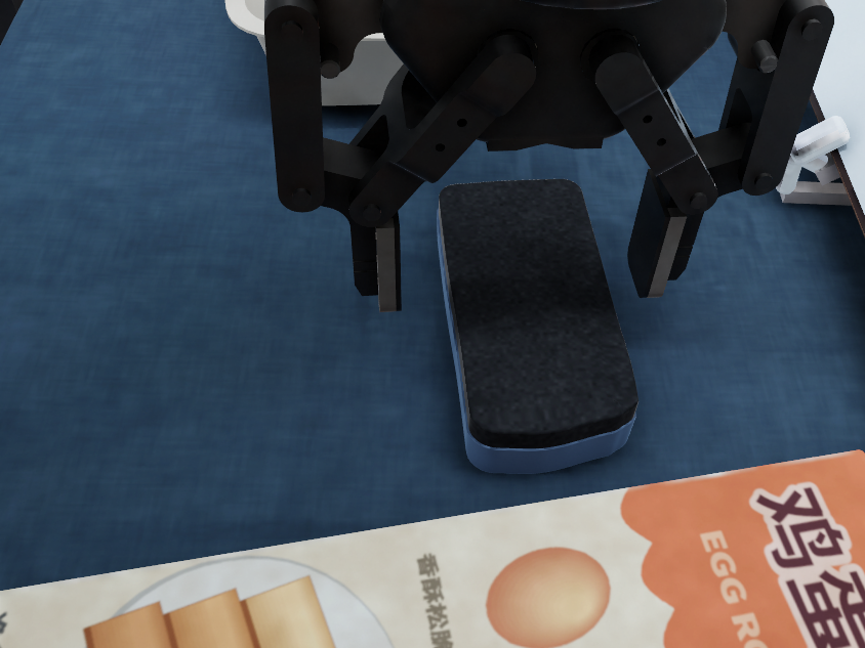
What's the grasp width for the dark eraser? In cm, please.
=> ~5.6 cm
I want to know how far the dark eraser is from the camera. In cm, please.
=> ~31.2 cm
